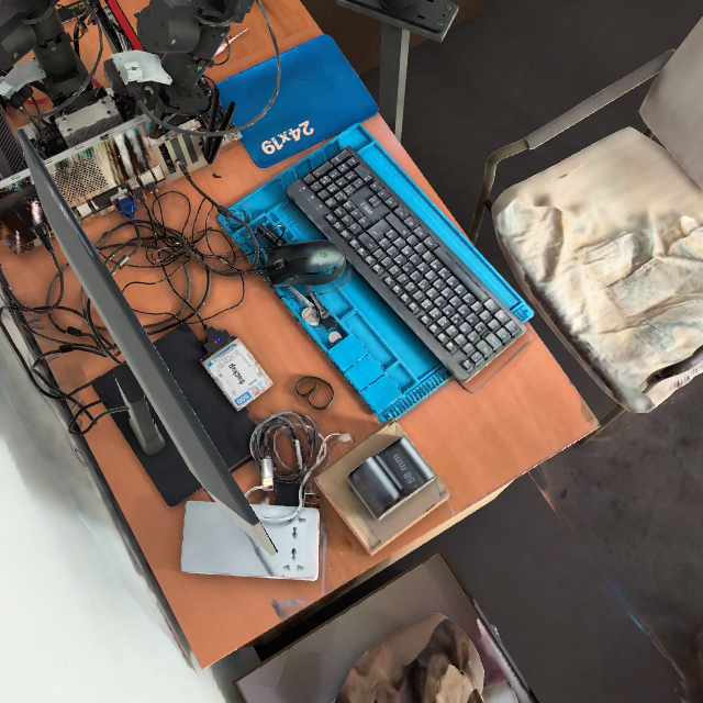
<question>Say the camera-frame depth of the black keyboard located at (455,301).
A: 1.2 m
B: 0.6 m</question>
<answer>A: 1.2 m</answer>
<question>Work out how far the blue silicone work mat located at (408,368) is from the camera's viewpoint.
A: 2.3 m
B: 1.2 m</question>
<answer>B: 1.2 m</answer>
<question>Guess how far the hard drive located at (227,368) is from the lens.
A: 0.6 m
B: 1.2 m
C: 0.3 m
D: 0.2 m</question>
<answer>B: 1.2 m</answer>
